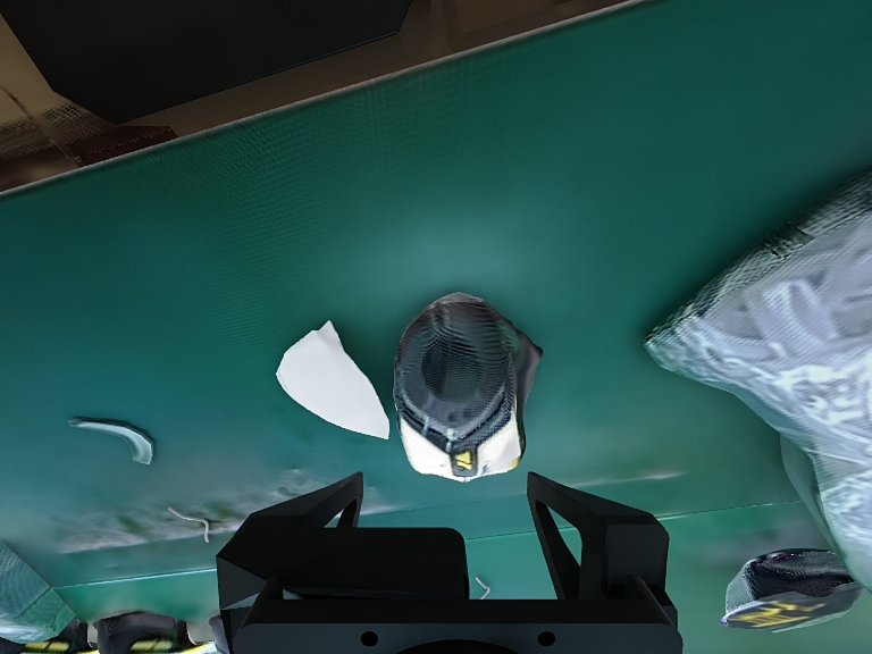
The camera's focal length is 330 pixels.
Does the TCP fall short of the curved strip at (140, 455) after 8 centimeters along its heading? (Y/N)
N
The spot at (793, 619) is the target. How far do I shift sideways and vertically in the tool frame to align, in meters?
right 0.273 meters, then down 0.152 meters
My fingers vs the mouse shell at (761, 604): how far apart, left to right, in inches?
right 9.3 inches
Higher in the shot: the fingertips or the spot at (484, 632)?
the fingertips
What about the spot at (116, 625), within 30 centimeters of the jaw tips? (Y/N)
N
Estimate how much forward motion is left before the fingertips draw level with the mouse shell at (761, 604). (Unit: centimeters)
around 4.7 centimeters
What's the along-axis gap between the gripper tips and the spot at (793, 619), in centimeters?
around 5.7 centimeters
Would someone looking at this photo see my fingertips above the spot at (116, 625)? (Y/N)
Y
